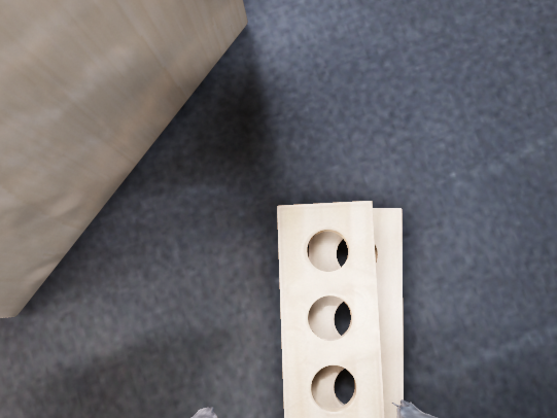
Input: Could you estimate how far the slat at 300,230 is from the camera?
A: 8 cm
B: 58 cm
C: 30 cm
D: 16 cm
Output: D
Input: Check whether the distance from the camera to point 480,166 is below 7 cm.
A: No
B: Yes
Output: A
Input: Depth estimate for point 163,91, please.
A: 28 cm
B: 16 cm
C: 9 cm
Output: B
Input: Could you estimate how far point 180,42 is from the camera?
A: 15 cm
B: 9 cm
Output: A
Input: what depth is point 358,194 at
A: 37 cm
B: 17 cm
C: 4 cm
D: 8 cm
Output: B
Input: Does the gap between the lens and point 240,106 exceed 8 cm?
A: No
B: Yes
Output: B
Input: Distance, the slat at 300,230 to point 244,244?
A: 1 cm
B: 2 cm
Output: B
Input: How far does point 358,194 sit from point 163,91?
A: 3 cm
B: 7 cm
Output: B
